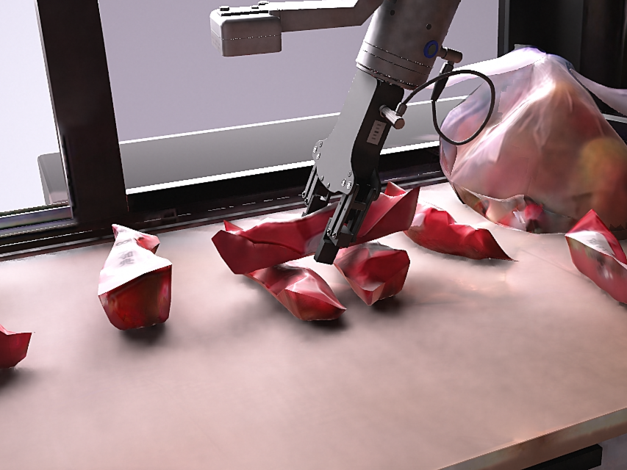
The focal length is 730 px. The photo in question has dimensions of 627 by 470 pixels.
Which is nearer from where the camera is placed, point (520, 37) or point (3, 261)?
point (3, 261)

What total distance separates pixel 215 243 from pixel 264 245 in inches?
1.53

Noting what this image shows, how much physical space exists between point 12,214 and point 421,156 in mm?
483

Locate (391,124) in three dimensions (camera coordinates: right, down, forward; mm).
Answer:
(58, -82, 545)

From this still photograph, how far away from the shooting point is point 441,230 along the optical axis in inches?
26.50

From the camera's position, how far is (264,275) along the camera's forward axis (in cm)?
61.5

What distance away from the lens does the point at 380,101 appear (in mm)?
558

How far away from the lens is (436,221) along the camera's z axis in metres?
0.678

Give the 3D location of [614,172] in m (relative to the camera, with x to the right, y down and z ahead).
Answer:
(0.274, -0.057, 0.674)

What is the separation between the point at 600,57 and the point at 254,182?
443 millimetres

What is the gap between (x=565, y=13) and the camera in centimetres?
88.7

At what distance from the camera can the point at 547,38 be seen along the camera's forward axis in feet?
3.032

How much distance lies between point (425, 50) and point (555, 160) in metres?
0.219

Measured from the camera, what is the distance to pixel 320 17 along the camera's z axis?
1.700 feet

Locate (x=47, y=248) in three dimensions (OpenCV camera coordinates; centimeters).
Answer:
(-27.1, 1.4, 74.5)

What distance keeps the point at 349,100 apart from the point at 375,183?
0.072 m

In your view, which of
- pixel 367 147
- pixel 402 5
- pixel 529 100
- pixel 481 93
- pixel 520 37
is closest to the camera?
pixel 402 5

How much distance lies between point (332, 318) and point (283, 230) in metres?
0.089

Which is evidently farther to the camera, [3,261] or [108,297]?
[3,261]

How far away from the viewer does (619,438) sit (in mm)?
455

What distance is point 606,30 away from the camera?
2.891 feet

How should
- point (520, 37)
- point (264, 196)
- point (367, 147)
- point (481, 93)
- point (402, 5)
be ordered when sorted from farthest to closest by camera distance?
point (520, 37) > point (264, 196) > point (481, 93) > point (367, 147) > point (402, 5)

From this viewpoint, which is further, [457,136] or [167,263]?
[457,136]
